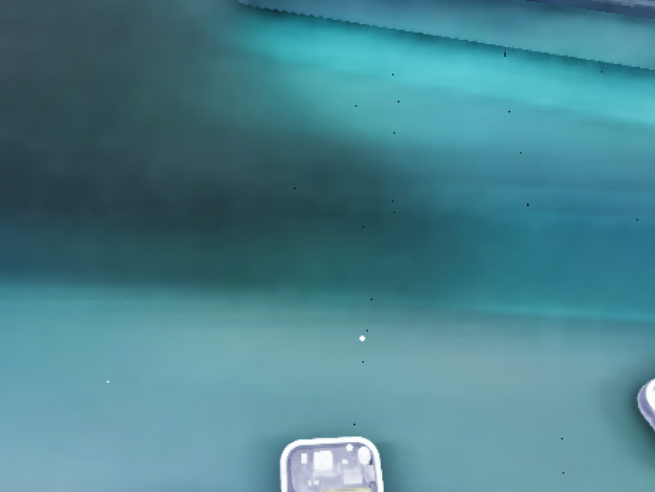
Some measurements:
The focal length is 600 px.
<question>Say the depth of the surface at (80, 330). In mm, please.</question>
<answer>268 millimeters</answer>
<question>Does the surface at (411, 401) or the surface at (458, 211) sit farther from the camera?</question>
<answer>the surface at (458, 211)</answer>
<question>distance camera the surface at (634, 269)
In mm, please.</question>
<answer>292 millimeters</answer>
